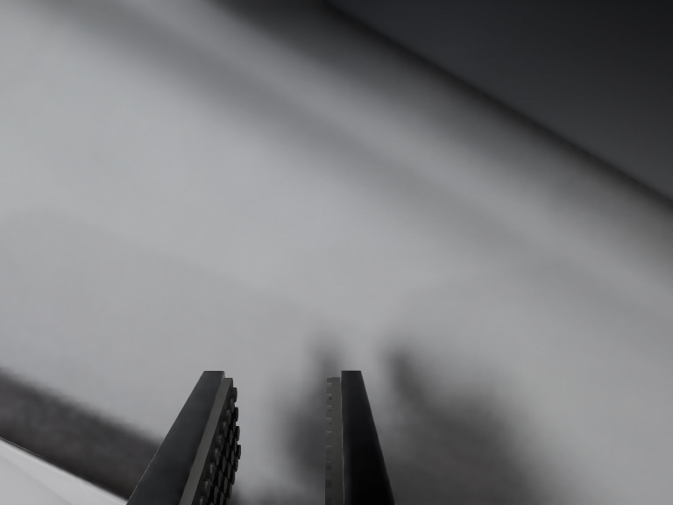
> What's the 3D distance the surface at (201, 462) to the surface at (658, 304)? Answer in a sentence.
My estimate is 18.9 centimetres.
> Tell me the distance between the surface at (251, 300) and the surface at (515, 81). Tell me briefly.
Roughly 13.4 centimetres.
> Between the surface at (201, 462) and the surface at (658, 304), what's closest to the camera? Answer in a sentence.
The surface at (201, 462) is closest.
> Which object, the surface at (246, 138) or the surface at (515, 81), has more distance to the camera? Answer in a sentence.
It's the surface at (246, 138).
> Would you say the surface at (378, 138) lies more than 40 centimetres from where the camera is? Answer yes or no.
No.
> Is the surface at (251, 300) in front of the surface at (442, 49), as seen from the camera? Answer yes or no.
No.
